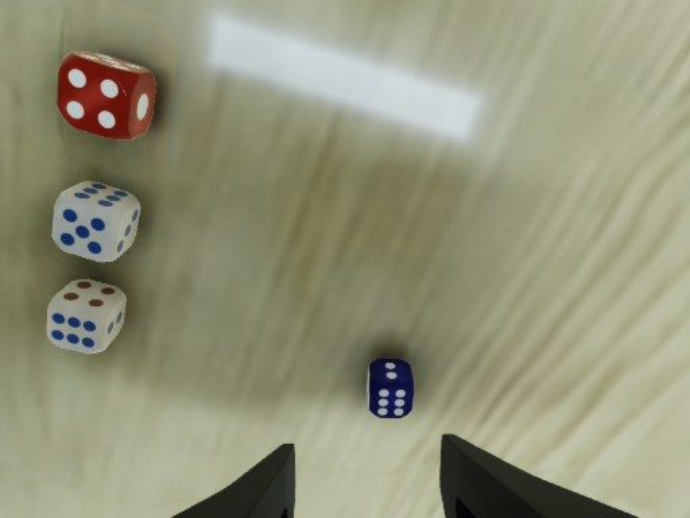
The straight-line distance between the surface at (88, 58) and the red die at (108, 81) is 0.6 cm.
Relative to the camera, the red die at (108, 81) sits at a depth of 8.5 cm.
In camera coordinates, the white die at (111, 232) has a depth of 9.9 cm.
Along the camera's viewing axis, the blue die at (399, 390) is 11.9 cm out.
